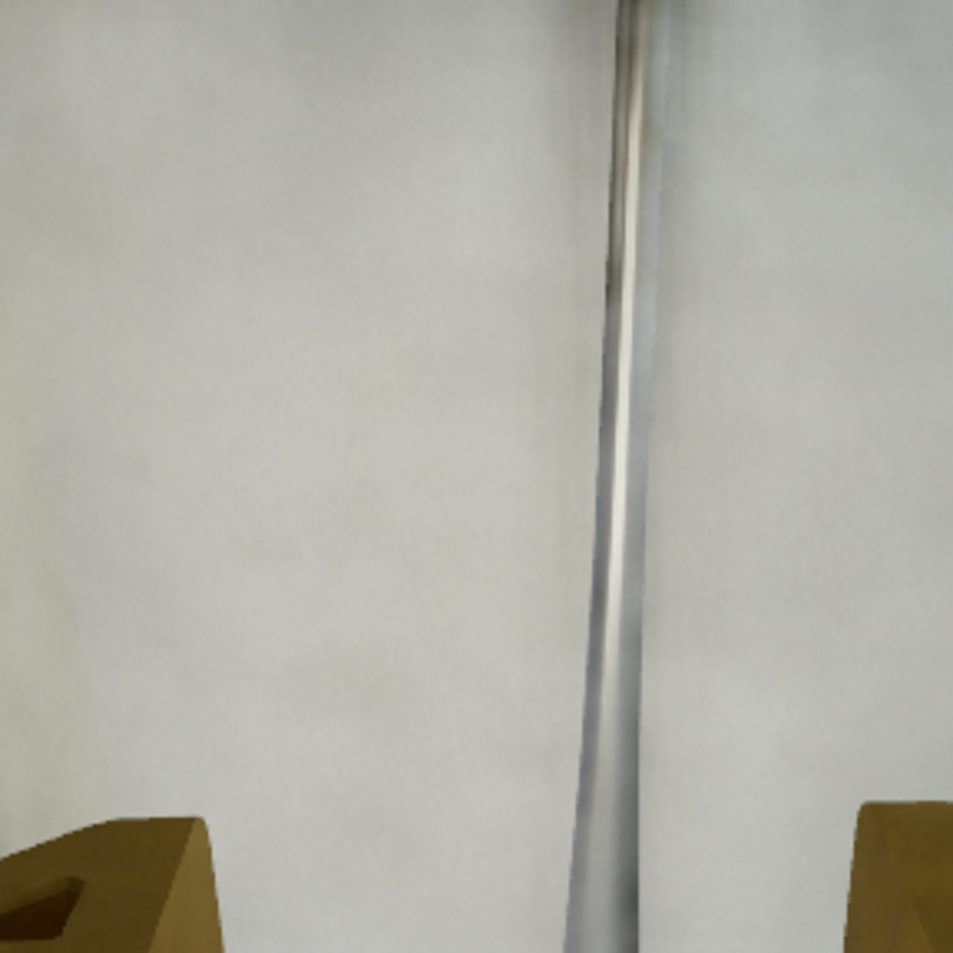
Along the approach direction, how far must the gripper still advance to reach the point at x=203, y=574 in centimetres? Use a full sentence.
Moving straight along its axis, the tool tip reaches the level of the point at x=203, y=574 after 6 cm.
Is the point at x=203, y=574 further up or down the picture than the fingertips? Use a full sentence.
The point at x=203, y=574 is further up in the picture.
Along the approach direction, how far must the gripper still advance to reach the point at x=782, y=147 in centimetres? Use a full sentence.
Moving straight along its axis, the tool tip reaches the level of the point at x=782, y=147 after 6 cm.
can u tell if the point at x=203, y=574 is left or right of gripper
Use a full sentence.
Relative to the end effector, the point at x=203, y=574 falls on the left.
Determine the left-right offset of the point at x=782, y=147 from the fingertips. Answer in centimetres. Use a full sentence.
Measured sideways from the fingers, the position of the point at x=782, y=147 is 2 cm to the right.
